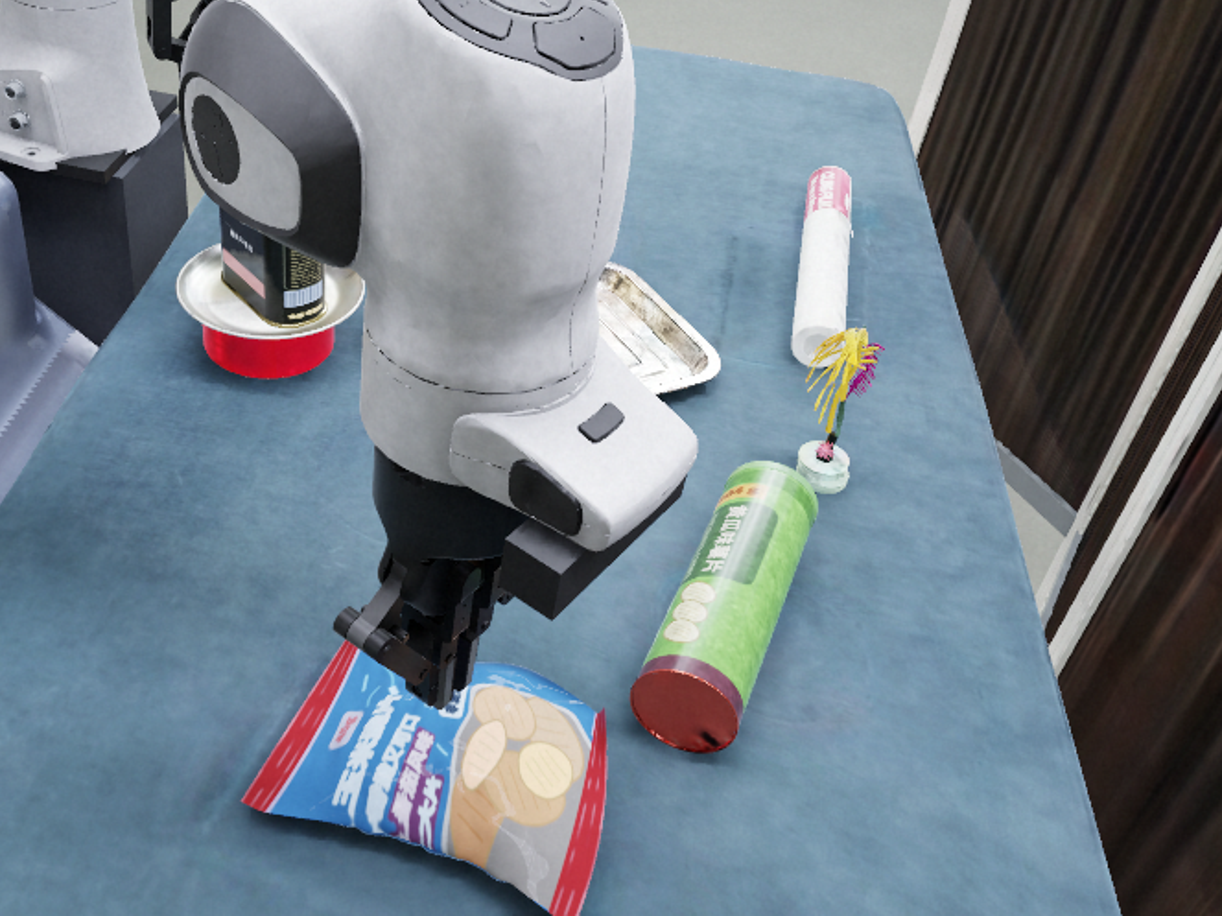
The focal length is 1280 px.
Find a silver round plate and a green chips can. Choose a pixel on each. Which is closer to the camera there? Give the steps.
Silver round plate: pixel (218, 310), depth ≈ 96.8 cm
Green chips can: pixel (701, 660), depth ≈ 73.1 cm
Compare the depths: 73.1 < 96.8
Closer to the camera: green chips can
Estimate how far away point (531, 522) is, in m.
0.47
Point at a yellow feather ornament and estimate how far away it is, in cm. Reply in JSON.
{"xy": [815, 456], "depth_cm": 96.4}
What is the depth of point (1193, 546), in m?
1.09
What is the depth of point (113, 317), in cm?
129.2
